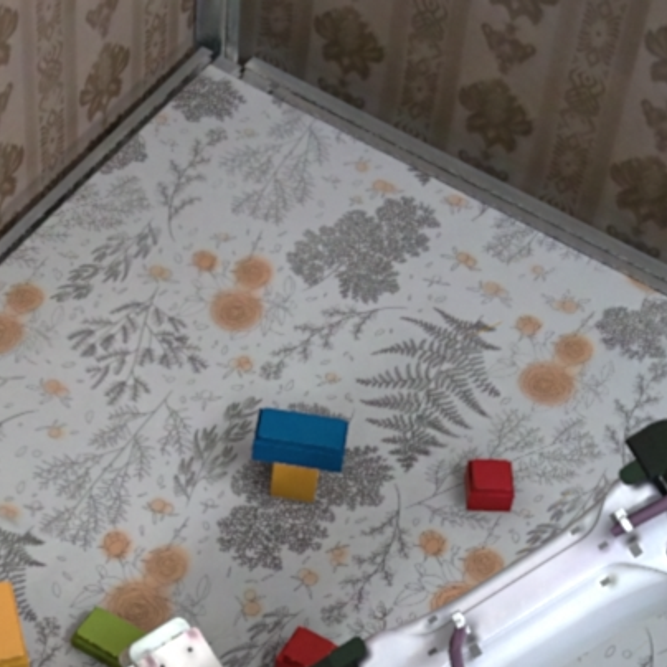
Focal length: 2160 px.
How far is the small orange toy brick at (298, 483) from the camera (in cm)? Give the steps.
Actual span ≈ 3.1 cm
Opposite edges: (272, 479), (316, 486)
Apparent span = √((316 - 272)² + (486 - 479)²) = 45 px
Depth = focal length · actual span / apparent span = 2160 · 3.1 / 45 = 148.8 cm
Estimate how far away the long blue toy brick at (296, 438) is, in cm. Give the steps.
Actual span ≈ 6.3 cm
Opposite edges: (254, 432), (344, 446)
Apparent span = √((344 - 254)² + (446 - 432)²) = 91 px
Depth = focal length · actual span / apparent span = 2160 · 6.3 / 91 = 149.5 cm
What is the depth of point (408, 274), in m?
1.667
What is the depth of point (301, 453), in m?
1.492
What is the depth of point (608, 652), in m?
1.470
